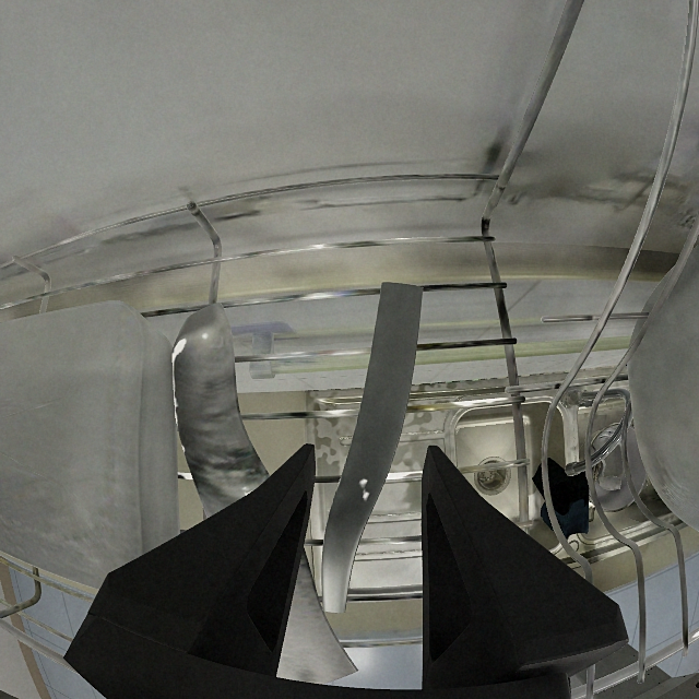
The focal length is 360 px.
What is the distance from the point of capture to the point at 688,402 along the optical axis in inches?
2.96

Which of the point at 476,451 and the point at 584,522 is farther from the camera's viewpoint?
the point at 476,451

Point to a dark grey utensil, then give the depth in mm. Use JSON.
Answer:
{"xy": [339, 537], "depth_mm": 125}

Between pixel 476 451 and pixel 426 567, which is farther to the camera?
pixel 476 451

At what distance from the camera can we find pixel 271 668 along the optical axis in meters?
0.07

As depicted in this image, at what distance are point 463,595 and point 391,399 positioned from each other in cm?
8.0

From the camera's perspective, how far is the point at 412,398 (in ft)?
2.62

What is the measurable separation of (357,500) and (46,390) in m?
0.14

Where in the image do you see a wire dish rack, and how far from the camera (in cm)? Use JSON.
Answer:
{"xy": [559, 46], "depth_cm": 6.4}

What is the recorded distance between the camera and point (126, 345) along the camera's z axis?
0.12 m

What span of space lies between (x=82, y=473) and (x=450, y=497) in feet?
0.42

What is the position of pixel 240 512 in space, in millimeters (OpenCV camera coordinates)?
(-22, 33, 66)

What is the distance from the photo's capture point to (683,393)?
0.255ft

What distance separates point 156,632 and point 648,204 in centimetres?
13.8

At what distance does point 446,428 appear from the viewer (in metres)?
0.79

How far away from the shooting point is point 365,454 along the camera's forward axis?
0.449ft

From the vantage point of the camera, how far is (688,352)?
3.04 inches

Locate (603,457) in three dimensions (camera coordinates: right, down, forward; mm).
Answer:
(418, 177, 478)

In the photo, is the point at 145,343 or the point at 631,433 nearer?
the point at 145,343
